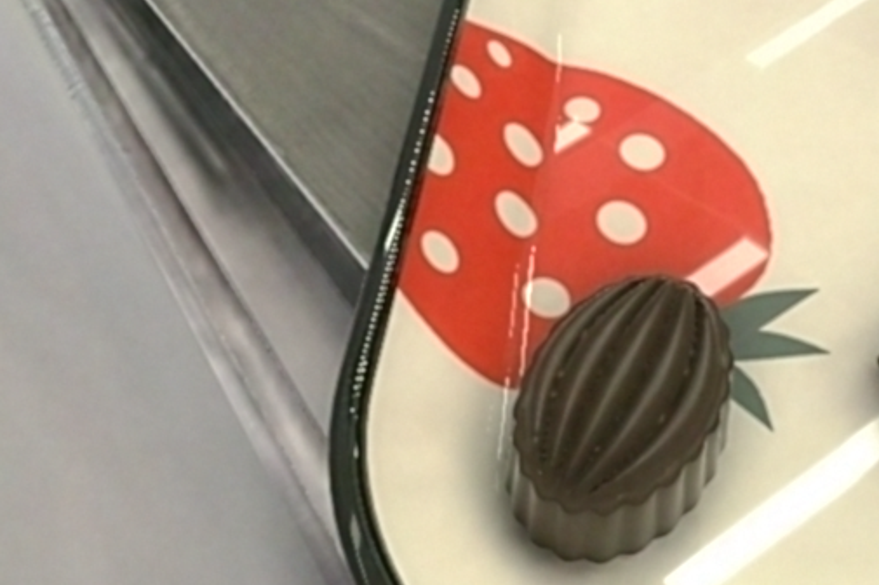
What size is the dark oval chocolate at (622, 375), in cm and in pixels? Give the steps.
Actual span ≈ 3.7 cm
Edges: (602, 563), (634, 275)
Span in pixels = √((634 − 602)² + (563 − 275)²) = 290 px
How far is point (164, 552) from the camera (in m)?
0.063
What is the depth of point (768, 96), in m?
0.111
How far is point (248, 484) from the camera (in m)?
0.112
